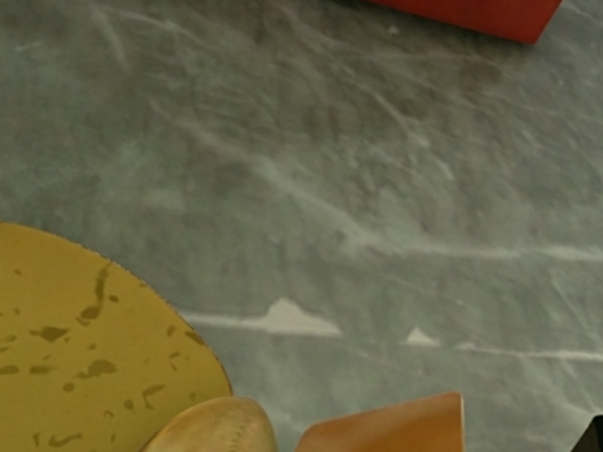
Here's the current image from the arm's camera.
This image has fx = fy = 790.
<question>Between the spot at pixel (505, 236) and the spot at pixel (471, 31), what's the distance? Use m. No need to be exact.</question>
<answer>0.10 m</answer>
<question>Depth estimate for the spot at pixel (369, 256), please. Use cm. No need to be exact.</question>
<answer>24 cm</answer>
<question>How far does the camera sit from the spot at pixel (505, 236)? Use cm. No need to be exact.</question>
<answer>26 cm</answer>
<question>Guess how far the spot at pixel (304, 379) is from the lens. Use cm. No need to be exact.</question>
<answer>21 cm</answer>
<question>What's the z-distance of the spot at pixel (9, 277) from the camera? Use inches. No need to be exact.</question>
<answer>6 in</answer>
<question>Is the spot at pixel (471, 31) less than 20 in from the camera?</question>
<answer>yes</answer>
